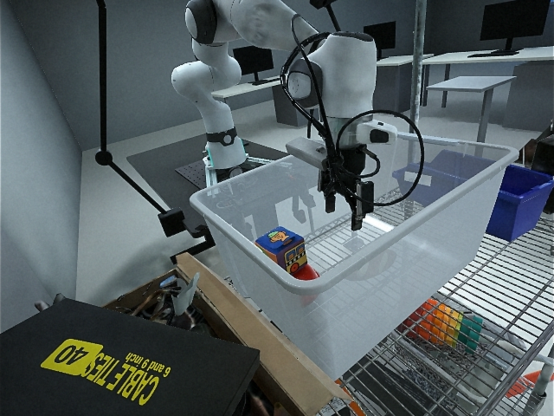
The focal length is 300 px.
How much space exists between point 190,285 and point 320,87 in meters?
0.387

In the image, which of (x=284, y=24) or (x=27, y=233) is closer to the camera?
(x=284, y=24)

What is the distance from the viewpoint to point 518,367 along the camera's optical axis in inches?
18.26

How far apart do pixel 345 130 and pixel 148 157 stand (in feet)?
4.987

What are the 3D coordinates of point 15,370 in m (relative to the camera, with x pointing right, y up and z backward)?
(-0.230, -0.142, -0.267)

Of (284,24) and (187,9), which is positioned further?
(187,9)

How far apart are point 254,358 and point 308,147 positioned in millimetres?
353

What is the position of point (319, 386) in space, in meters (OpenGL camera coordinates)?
(0.042, -0.176, -0.301)

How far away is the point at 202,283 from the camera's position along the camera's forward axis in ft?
1.471

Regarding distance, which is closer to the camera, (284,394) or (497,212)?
(284,394)

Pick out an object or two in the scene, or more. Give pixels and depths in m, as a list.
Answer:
- curled whitish strip (183, 295): 0.360 m

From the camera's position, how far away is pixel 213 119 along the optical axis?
1127 mm

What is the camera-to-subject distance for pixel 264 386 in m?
0.343

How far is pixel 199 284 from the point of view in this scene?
0.443 meters

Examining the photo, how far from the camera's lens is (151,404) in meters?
0.245

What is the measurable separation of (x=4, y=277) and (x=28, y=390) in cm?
132.0

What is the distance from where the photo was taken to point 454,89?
203.0cm

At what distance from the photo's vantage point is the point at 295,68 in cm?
55.4
